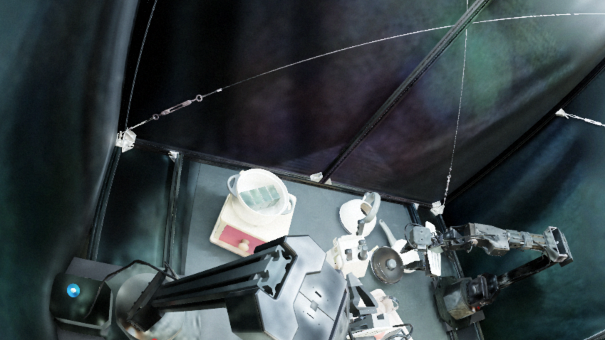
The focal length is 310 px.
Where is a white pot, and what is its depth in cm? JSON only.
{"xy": [261, 215], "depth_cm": 58.3}
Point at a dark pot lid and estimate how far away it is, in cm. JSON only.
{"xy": [383, 264], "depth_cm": 85.0}
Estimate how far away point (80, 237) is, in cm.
45.4
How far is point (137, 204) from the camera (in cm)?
61.2
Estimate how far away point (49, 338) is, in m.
0.281
